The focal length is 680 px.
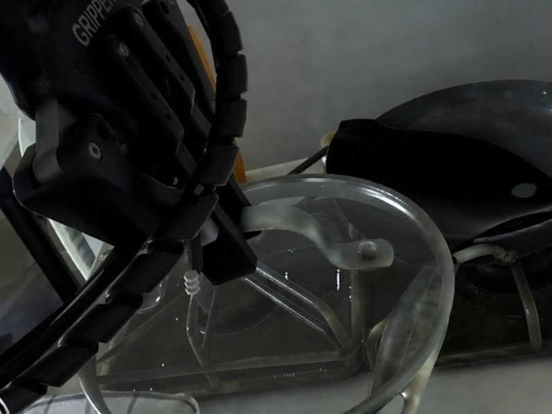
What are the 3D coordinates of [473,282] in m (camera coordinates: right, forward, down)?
(0.153, 0.540, 0.059)

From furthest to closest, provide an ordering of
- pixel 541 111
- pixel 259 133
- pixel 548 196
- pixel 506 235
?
pixel 259 133
pixel 541 111
pixel 548 196
pixel 506 235

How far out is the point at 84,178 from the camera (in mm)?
187

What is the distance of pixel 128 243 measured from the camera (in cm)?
22.3

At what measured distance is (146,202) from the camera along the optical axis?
0.207 meters

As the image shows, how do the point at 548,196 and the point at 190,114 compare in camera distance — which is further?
the point at 548,196

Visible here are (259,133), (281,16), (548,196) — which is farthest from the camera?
(259,133)

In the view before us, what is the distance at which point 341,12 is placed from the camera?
2.170 ft

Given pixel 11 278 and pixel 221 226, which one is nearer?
pixel 221 226

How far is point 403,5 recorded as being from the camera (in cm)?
65.4

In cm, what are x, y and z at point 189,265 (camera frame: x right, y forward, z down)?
(-3.2, 25.0, 2.1)

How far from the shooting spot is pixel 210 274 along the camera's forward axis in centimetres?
27.5

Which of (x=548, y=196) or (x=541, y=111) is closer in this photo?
(x=548, y=196)

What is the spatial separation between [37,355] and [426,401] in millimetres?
311

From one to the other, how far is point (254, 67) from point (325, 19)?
3.34 inches

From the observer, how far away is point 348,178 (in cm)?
34.6

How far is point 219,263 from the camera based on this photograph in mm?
271

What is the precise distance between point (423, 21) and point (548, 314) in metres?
0.306

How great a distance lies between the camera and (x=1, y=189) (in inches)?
64.43

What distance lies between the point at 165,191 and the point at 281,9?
480 mm

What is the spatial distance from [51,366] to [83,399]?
0.315 m

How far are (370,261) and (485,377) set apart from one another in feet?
0.715

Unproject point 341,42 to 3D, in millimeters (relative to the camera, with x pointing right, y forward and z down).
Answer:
(62, 679, -160)
